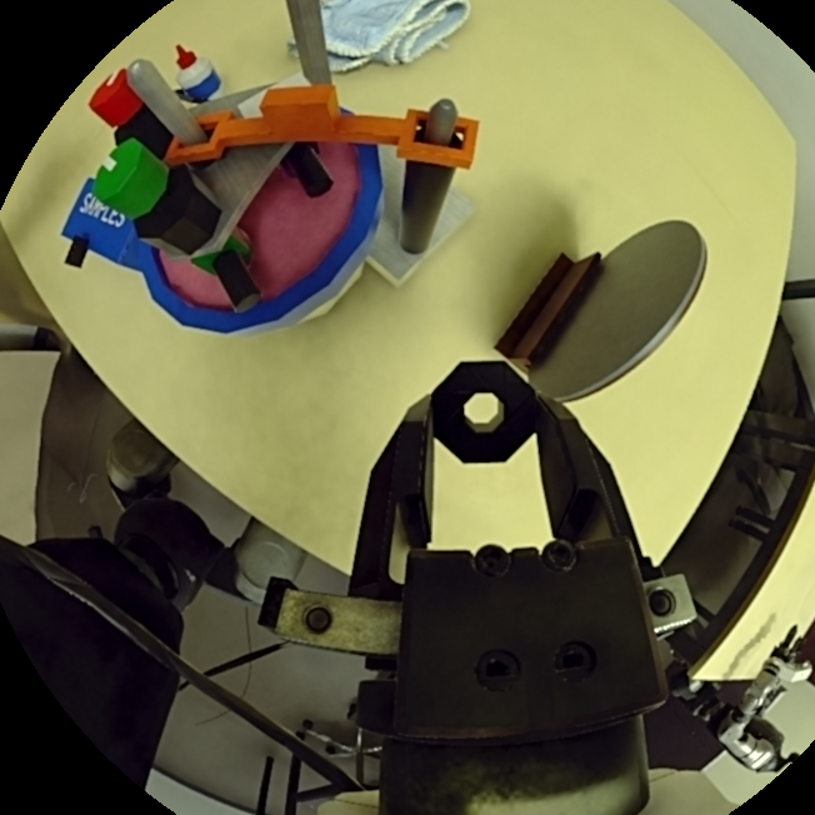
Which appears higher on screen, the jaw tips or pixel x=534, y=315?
pixel x=534, y=315
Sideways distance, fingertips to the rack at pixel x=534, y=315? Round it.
right by 5cm
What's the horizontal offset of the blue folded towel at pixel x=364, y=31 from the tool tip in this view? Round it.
left by 9cm
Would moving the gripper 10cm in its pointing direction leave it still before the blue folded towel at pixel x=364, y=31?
yes
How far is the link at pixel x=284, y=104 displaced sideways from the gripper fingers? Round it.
left by 7cm
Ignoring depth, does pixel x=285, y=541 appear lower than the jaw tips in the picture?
yes
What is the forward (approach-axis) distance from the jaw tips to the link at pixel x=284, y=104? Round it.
2cm
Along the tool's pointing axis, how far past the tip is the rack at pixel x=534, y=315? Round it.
15cm
